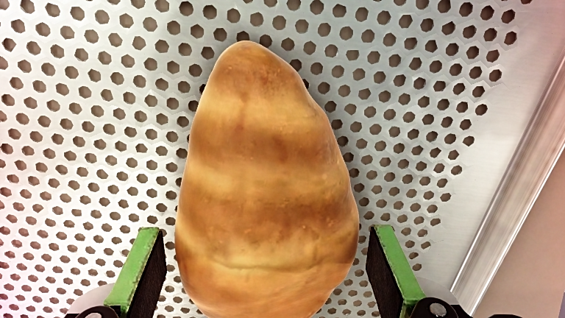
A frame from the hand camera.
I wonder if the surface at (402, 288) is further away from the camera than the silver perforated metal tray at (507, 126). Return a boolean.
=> false
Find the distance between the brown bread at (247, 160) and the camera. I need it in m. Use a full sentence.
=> The range from the camera to the brown bread at (247, 160) is 0.11 metres.
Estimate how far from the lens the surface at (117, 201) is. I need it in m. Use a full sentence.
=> Looking through the camera, the surface at (117, 201) is about 0.16 metres away.
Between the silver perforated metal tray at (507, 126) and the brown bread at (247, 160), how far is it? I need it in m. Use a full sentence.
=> The real-world distance between the brown bread at (247, 160) and the silver perforated metal tray at (507, 126) is approximately 0.11 metres.
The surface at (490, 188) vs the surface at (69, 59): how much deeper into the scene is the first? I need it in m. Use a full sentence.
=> Relative to the surface at (69, 59), the surface at (490, 188) is further back by 0.03 metres.
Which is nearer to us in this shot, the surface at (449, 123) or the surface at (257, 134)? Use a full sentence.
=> The nearer to the camera, of the surface at (449, 123) and the surface at (257, 134), is the surface at (257, 134).
